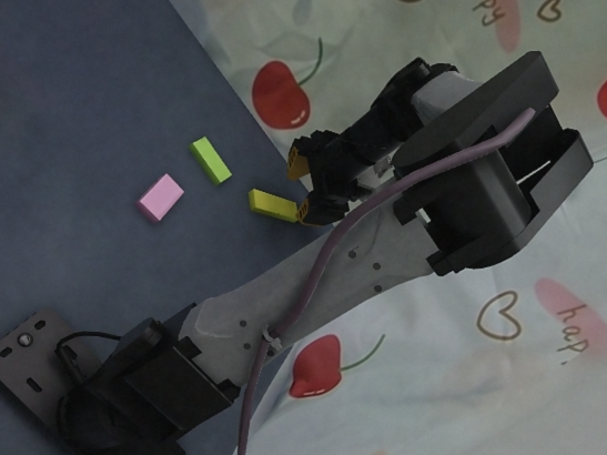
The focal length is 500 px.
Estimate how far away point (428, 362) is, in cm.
58.6
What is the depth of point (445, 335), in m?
0.59
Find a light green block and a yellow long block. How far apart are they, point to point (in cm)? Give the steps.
Light green block: pixel (218, 165), depth ~ 68.8 cm
Yellow long block: pixel (285, 206), depth ~ 77.8 cm
Offset across the image ~ 9.6 cm
Depth offset = 77.8 - 68.8 = 9.0 cm
Total distance = sqrt(offset across the image**2 + depth offset**2) = sqrt(9.6**2 + 9.0**2) = 13.2 cm
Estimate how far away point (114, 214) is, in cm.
54.9
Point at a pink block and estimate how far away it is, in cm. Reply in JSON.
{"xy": [151, 209], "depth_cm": 57.4}
